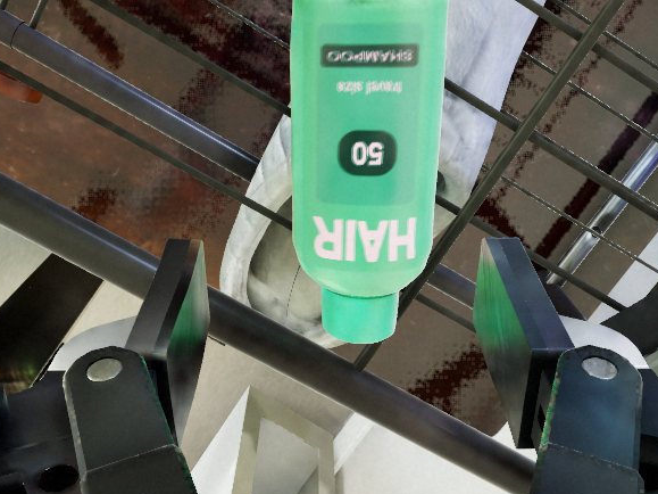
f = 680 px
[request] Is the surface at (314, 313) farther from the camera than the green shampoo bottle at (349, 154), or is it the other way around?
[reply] surface at (314, 313)
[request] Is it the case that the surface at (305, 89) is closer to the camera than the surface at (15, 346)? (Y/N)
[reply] Y
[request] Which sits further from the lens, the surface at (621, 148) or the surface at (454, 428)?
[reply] surface at (621, 148)
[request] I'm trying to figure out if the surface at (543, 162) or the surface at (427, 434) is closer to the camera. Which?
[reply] surface at (427, 434)
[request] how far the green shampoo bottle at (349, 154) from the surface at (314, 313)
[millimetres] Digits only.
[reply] 209
